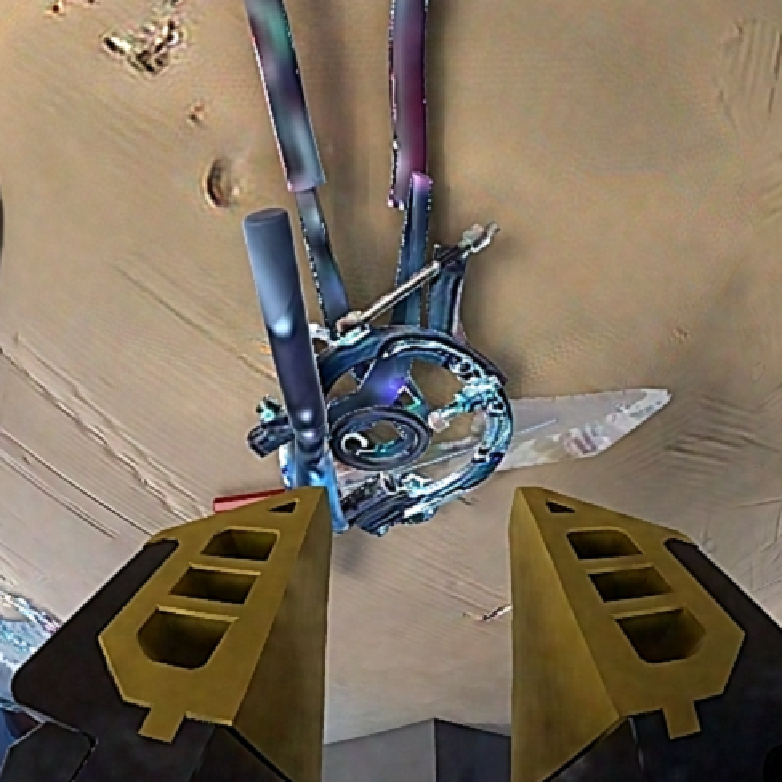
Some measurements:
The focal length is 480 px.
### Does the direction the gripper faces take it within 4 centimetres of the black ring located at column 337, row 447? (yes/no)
No.

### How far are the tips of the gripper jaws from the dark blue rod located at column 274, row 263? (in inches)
4 inches.

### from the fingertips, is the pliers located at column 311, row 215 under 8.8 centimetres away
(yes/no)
No.

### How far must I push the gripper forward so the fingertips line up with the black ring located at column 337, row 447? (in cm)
10 centimetres.

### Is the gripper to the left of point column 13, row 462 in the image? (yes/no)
No.

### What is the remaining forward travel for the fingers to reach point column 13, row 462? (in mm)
117 millimetres.

